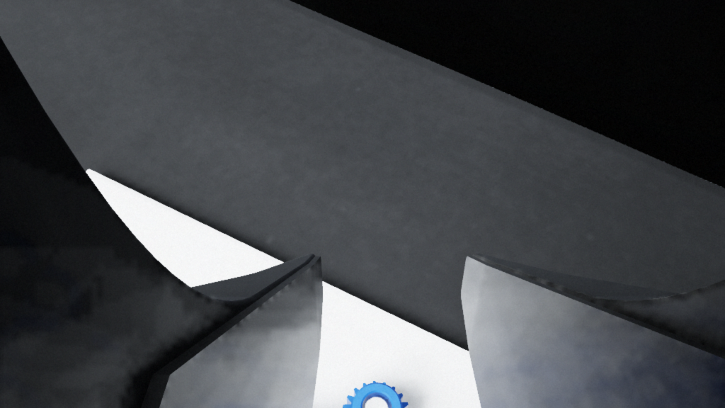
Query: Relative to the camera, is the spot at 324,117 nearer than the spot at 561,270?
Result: No.
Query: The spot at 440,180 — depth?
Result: About 282mm.
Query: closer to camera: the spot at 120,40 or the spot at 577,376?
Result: The spot at 577,376.
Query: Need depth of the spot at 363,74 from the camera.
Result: About 315mm.
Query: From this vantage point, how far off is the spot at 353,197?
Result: About 277mm.
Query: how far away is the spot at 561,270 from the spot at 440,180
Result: About 62mm.
